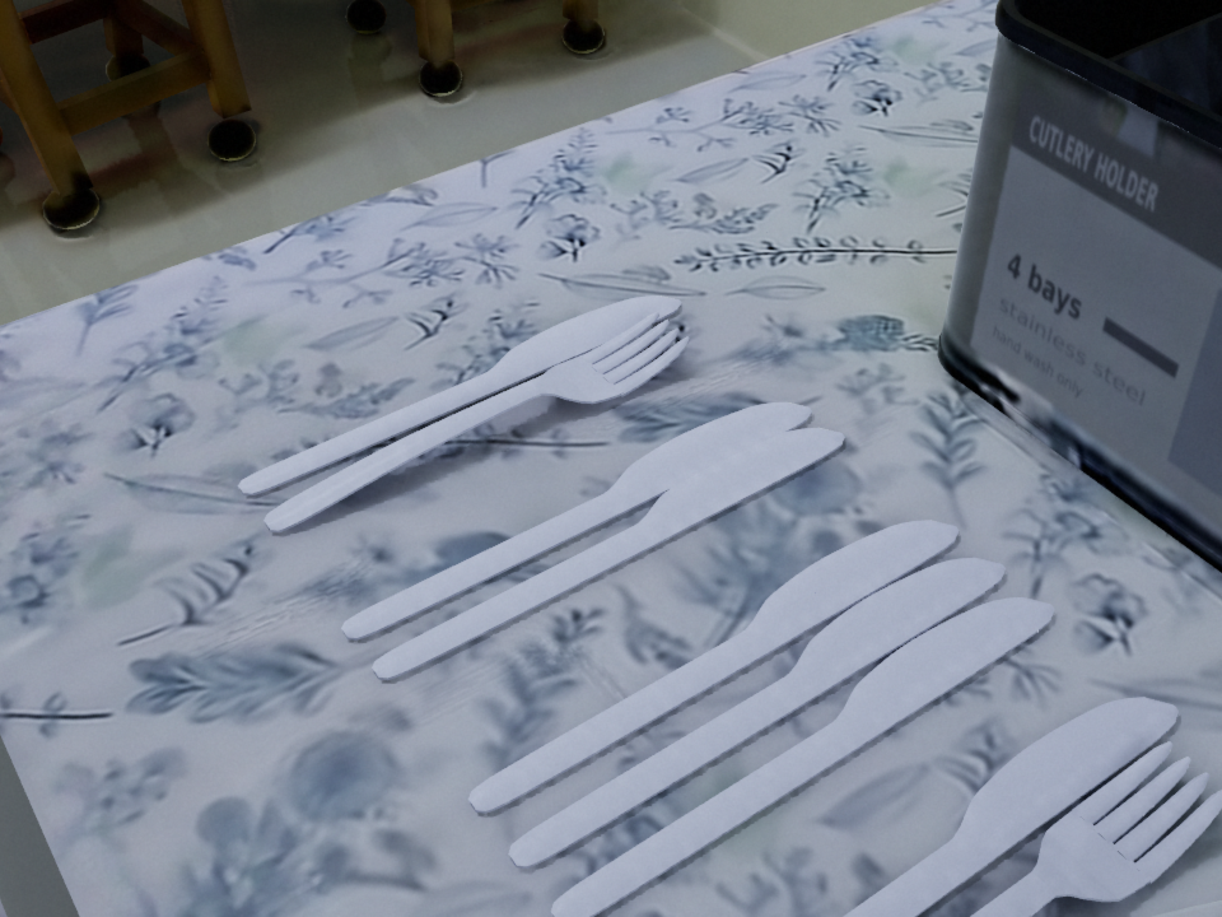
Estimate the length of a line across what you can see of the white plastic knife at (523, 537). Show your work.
True size ≈ 16.8 cm
Opposite edges: (341, 628), (794, 403)
Apparent size = √((794 − 341)² + (628 − 403)²) = 506 px
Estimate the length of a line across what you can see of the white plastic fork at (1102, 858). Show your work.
True size ≈ 2.5 cm
Opposite edges: (1067, 814), (1131, 893)
Apparent size = √((1131 − 1067)² + (893 − 814)²) = 102 px
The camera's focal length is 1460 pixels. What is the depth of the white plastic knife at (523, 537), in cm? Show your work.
Distance = focal length × true size / apparent size = 1460 × 16.8 / 506 = 48.5 cm
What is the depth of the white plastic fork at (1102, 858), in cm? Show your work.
Distance = focal length × true size / apparent size = 1460 × 2.5 / 102 = 35.8 cm
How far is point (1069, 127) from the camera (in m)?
0.422
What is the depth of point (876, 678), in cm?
40.9
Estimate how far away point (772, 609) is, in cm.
42.7
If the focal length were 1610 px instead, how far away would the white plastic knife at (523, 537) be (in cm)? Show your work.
Distance = focal length × true size / apparent size = 1610 × 16.8 / 506 = 53.5 cm
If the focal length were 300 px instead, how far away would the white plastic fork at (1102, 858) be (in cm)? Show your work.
Distance = focal length × true size / apparent size = 300 × 2.5 / 102 = 7.4 cm
